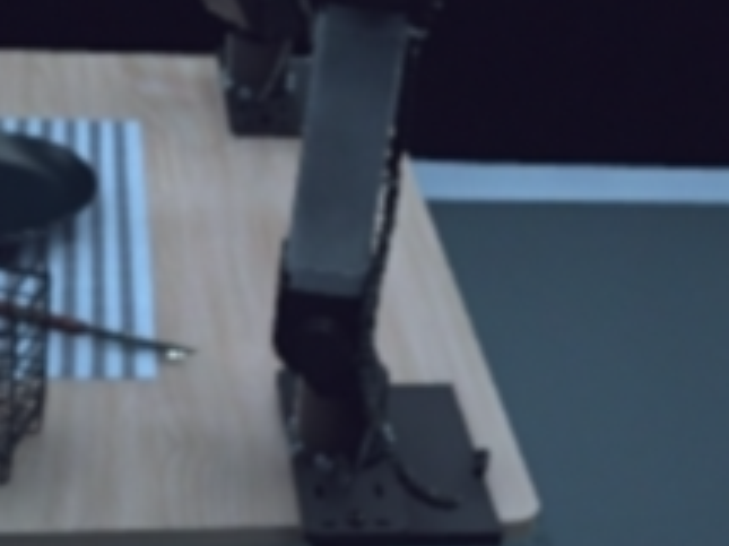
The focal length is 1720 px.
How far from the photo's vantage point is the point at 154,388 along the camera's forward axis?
1270mm

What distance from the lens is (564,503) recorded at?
231.6cm

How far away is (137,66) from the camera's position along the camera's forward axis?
1.790 meters

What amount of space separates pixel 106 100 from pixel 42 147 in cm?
17.7

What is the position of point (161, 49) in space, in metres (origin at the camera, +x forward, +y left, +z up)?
(2.985, 0.352, 0.387)

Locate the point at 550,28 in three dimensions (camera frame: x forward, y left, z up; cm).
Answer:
(302.6, -32.8, 42.9)

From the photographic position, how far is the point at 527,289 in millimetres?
2819

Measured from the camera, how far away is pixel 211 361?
4.296ft

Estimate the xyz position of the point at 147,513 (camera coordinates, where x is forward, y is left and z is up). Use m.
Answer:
(1.140, 0.143, -0.159)

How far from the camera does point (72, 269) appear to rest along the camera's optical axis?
1.407 metres

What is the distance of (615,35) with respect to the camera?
303.2cm

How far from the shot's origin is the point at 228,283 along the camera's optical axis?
4.641 feet

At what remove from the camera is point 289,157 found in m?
1.631
